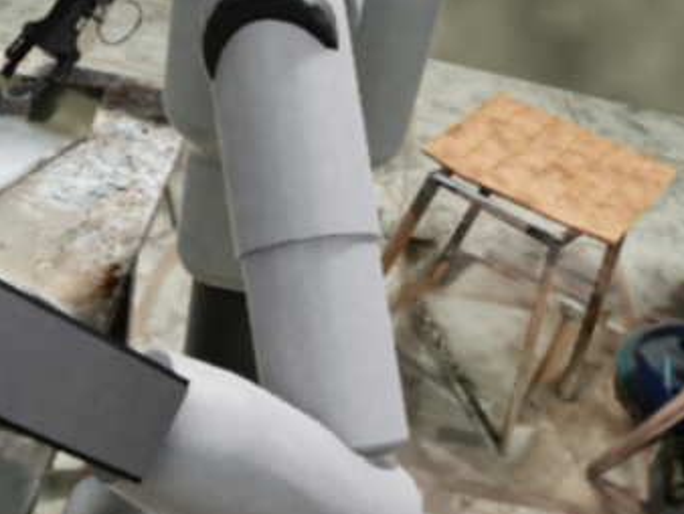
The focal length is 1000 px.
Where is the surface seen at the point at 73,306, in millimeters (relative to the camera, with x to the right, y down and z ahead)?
(-281, 52, 1020)

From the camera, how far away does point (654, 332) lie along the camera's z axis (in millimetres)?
2345

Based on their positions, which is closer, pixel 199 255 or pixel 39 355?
pixel 39 355

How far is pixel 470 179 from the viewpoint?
2.046 meters

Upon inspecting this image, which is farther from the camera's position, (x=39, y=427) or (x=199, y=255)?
(x=199, y=255)

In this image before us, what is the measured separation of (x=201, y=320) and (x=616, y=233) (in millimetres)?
1185

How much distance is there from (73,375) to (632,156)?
6.537 ft

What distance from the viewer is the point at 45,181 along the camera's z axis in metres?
1.202

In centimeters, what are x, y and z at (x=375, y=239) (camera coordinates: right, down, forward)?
(1.9, -1.0, 60.5)

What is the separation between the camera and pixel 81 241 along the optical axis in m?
1.115

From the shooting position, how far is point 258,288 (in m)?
0.586

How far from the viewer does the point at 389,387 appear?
58.0cm

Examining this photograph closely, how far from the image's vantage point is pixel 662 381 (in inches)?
88.32

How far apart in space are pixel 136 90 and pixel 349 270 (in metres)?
0.946

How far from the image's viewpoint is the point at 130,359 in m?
0.438

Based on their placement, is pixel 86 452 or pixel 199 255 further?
pixel 199 255

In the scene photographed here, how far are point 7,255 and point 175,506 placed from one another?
65.6 centimetres
